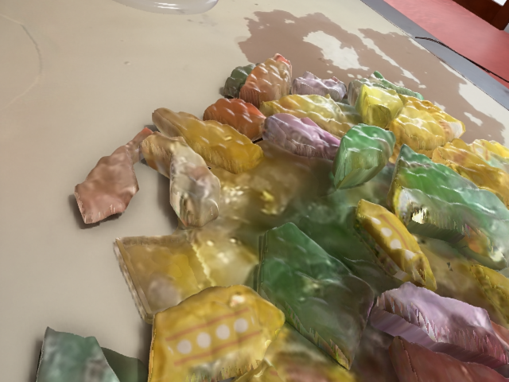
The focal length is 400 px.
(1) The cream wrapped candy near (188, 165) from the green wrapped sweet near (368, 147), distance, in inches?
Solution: 2.2 inches
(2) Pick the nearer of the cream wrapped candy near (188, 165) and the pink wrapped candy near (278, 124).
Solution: the cream wrapped candy
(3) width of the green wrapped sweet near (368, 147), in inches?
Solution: 0.6 inches
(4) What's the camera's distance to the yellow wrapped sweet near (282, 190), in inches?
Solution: 5.2 inches
